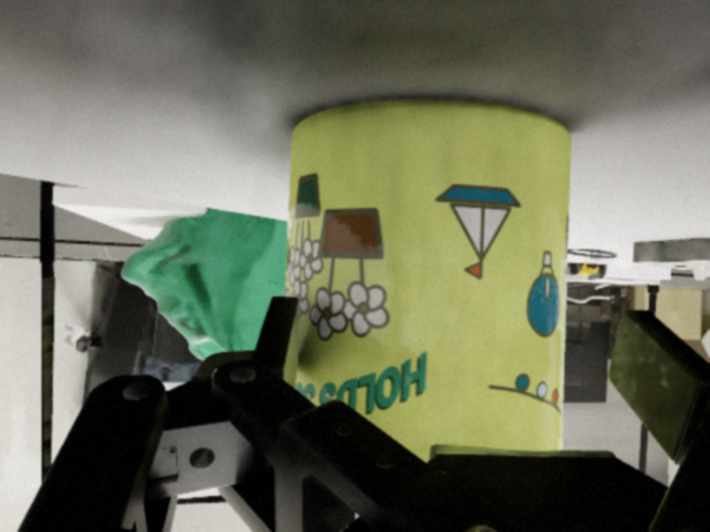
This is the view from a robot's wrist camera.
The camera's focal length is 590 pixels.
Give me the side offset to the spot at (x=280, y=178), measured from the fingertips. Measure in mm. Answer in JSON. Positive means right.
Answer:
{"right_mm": -62}
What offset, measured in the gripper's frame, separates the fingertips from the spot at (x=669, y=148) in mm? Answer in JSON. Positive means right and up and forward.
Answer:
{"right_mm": 73, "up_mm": 42, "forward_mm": 34}
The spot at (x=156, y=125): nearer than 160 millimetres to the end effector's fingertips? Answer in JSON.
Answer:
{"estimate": true}
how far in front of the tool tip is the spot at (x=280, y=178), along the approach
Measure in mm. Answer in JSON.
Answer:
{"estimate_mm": 122}
